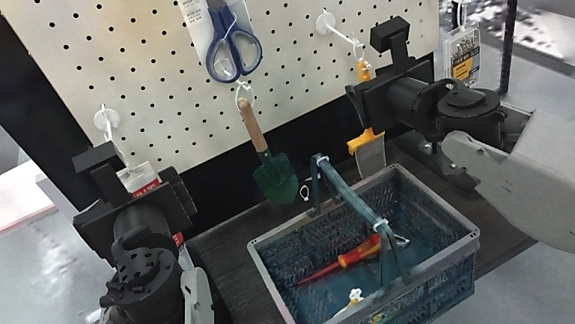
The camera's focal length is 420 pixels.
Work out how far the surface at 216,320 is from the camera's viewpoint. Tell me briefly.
Depth: 76.1 cm.
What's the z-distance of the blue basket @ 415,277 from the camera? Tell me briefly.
Estimated at 57.4 cm.
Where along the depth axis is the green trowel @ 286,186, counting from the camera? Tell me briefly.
That's 69.1 cm.
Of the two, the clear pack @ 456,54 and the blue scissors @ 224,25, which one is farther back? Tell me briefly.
My answer is the clear pack.
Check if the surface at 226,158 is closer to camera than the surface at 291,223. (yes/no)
no
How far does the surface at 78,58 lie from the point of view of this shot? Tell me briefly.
I'd say 52.8 cm.
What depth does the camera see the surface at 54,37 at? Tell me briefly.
50.6 cm from the camera.
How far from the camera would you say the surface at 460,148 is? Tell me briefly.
It's about 42.9 cm away.
